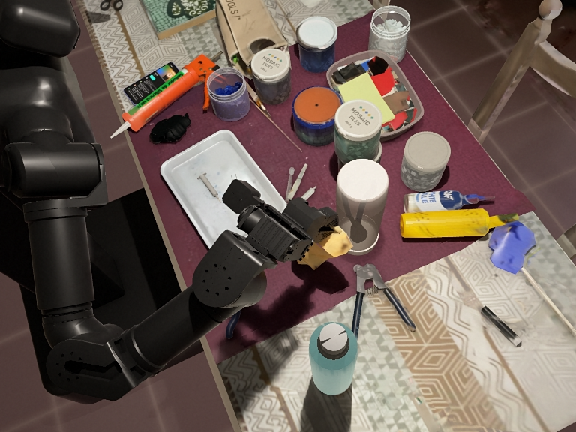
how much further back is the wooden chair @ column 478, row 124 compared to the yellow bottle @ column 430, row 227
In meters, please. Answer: about 0.22 meters
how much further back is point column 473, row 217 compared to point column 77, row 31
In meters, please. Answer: about 0.32 meters
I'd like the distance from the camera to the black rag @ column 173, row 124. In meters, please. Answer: about 1.37 meters
